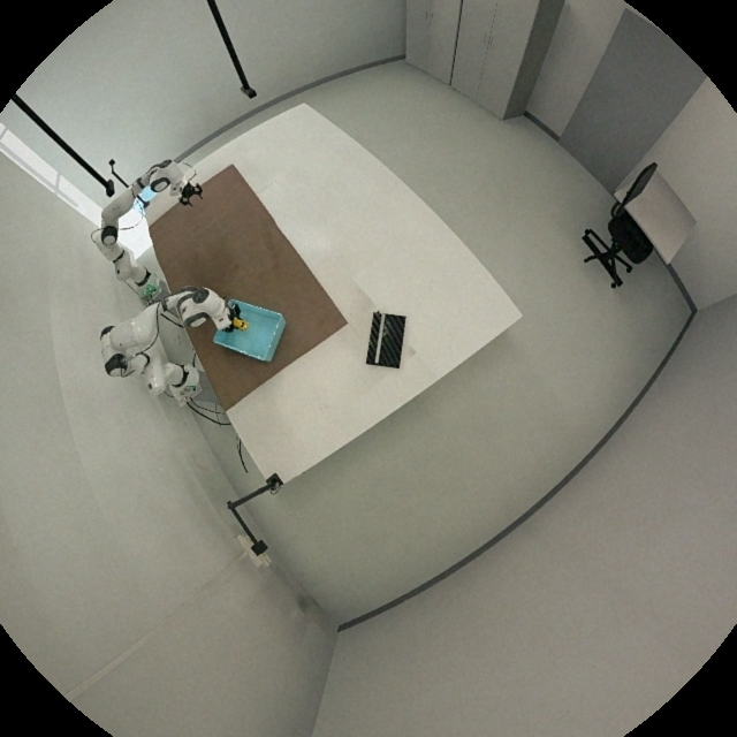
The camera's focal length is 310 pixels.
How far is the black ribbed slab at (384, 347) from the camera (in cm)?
153.2
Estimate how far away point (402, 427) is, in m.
2.150
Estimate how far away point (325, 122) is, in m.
1.778
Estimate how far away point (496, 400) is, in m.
2.139
